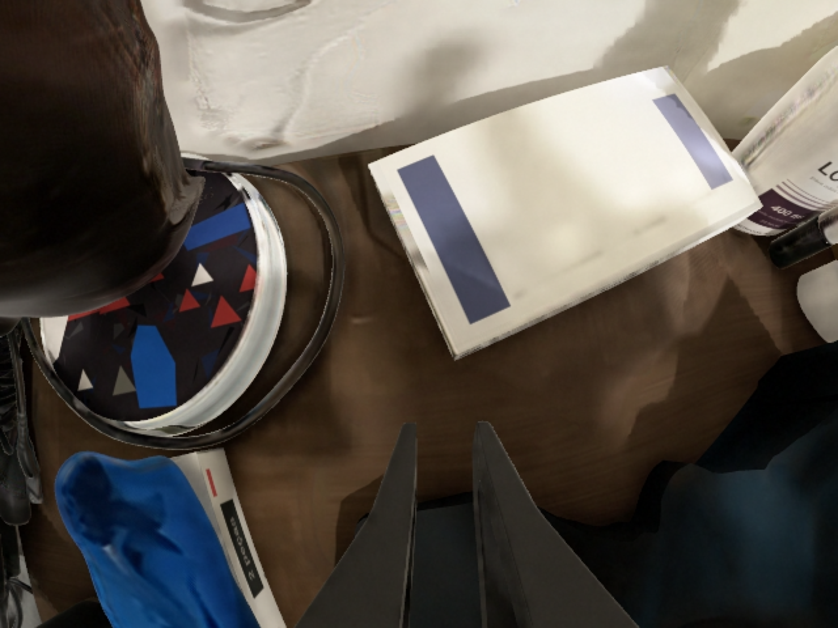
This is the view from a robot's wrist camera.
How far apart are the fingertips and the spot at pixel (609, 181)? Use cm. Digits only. 13.7
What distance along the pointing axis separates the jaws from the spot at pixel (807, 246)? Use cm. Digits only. 9.5
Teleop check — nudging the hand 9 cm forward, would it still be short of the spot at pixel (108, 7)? No
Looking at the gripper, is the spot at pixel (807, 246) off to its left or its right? right
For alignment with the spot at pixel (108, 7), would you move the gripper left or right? left
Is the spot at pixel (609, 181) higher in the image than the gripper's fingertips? Yes
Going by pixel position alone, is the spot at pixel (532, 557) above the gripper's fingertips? No
